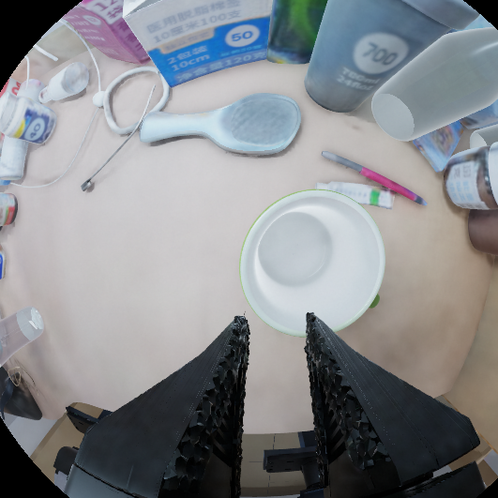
Input: For this image, determine the depth of the light blue hairbrush at (264, 114). Answer in a sentence.
Output: The light blue hairbrush at (264, 114) is at a depth of 18.2 centimeters.
Input: Is the gripper lined up with the light blue hairbrush at (264, 114) to within 4.6 centimeters? True or false?
Output: false
Input: What two moves in the plane perpendicular to the gripper's axis would put the TCP in line with the pink pen at (378, 178)? Answer in a sentence.
Output: The alignment correction needed for the pink pen at (378, 178) in the end effector's frame is 11.5 centimeters right and 5.2 centimeters up.
Input: What distance along the pointing axis separates the jaws from the brown jar at (464, 186)? Answer in a sentence.
Output: Along where the gripper points, the separation between its tips and the brown jar at (464, 186) is 13.6 centimeters.
Input: Fingertip proximity: point (359, 83) or point (169, 73)? Answer in a sentence.
Output: Measured against point (359, 83) and point (169, 73), the gripper tips sit closer to point (359, 83).
Input: How far does the TCP still need to travel forward to reach the level of the pink pen at (378, 178)? Answer in a sentence.
Output: The fingertips would draw level with the pink pen at (378, 178) after a forward move of 15.5 centimeters.
